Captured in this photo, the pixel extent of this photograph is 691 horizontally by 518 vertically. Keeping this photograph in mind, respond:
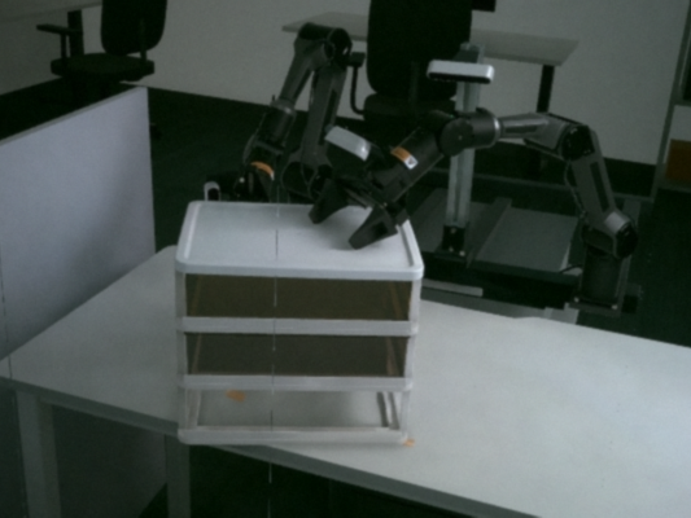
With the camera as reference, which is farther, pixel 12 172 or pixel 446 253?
pixel 446 253

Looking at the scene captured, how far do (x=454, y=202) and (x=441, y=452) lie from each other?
0.656 metres

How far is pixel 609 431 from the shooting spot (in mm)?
1379

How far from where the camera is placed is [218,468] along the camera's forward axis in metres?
2.445

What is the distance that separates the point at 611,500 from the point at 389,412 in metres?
0.348

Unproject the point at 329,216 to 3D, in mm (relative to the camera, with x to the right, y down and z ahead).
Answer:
(-24, -65, 1367)

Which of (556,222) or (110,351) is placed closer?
(110,351)

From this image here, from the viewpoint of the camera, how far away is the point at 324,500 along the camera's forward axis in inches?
92.34

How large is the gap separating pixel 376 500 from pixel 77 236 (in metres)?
0.929

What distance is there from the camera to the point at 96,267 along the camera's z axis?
1.897 metres

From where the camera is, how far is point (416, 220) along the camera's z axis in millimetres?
2220

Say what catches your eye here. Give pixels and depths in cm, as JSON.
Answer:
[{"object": "white drawer cabinet", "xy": [323, 315], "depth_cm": 122.5}]

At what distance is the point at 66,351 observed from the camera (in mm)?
1508

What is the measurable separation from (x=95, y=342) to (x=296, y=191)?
1.724ft

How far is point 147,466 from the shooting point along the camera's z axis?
2257 mm

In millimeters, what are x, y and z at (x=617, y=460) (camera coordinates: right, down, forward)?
(402, 298, 1312)

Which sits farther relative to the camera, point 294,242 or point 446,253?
point 446,253

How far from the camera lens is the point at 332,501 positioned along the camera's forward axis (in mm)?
2188
